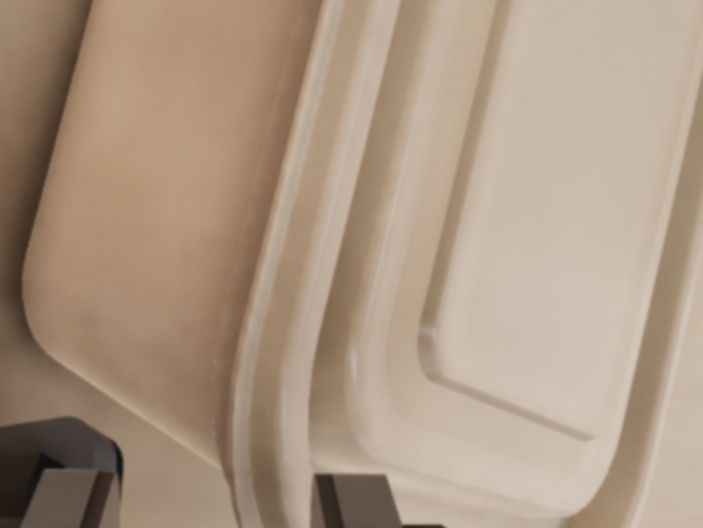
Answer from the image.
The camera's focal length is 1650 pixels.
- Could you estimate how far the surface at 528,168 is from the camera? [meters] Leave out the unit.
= 0.216
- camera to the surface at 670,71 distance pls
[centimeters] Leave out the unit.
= 25.4
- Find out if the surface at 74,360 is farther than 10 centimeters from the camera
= yes
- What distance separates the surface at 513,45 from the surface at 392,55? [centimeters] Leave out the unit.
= 1.9
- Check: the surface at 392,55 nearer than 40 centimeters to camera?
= yes
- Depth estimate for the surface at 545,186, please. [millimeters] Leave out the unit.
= 221
